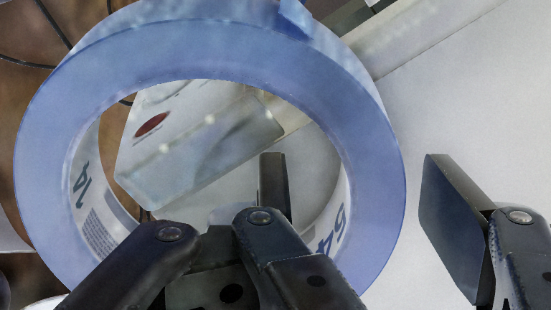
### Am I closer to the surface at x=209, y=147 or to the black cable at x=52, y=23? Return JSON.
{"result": "surface at x=209, y=147"}

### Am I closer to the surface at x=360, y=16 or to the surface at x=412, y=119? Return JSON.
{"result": "surface at x=412, y=119"}

